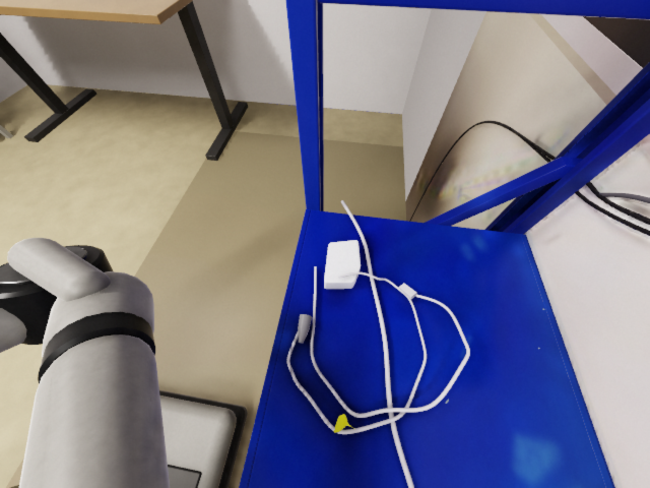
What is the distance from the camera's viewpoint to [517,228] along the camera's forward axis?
1.406ft

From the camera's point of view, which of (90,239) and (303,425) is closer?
(303,425)

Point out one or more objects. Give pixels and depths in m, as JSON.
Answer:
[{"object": "long white cable", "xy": [385, 356], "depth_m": 0.317}, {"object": "thin white cable", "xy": [339, 425], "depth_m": 0.271}]

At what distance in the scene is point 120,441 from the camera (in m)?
0.120

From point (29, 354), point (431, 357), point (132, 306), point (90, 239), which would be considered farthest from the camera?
point (90, 239)

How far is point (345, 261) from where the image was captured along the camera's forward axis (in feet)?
1.215

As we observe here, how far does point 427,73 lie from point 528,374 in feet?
4.794

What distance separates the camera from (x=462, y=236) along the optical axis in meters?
0.429

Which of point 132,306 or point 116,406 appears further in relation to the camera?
point 132,306

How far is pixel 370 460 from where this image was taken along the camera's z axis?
27.1 centimetres

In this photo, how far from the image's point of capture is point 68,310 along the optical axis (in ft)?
0.600

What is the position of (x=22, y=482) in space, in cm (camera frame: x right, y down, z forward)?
(-13.8, 10.9, 11.0)

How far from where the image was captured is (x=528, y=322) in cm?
35.1

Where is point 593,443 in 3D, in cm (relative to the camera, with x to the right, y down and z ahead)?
(31.1, 23.1, 27.9)

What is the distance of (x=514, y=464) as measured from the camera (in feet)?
0.884

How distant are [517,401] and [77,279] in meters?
0.480

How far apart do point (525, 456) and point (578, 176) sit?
0.355 m

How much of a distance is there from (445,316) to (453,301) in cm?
2.9
